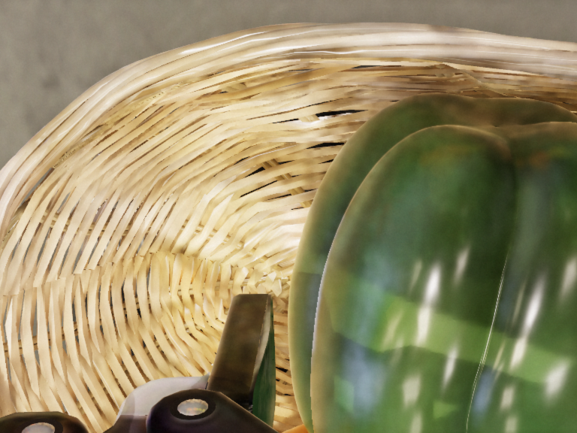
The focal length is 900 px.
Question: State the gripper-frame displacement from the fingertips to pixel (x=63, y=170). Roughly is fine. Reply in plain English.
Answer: 9cm to the left, 2cm up and 3cm forward in the hand's frame.

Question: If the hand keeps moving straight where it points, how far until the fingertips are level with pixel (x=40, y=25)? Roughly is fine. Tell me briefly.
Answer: 8cm.

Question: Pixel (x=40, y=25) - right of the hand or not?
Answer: no

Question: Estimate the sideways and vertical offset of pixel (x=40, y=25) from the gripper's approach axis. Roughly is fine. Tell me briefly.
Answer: It's 11cm to the left and 4cm up.

